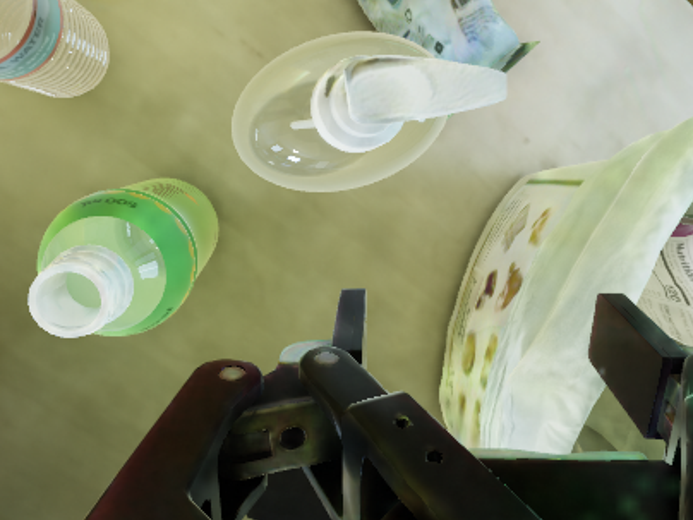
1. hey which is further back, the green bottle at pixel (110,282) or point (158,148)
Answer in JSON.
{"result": "point (158,148)"}
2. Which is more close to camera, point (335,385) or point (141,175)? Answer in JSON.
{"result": "point (335,385)"}
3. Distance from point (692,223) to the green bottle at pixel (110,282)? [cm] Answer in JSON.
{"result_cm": 29.3}
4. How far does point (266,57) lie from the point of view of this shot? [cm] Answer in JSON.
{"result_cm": 39.0}
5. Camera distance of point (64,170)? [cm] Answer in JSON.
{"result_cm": 38.6}
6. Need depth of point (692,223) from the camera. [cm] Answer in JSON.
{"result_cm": 30.7}
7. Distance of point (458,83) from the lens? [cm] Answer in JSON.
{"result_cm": 14.7}
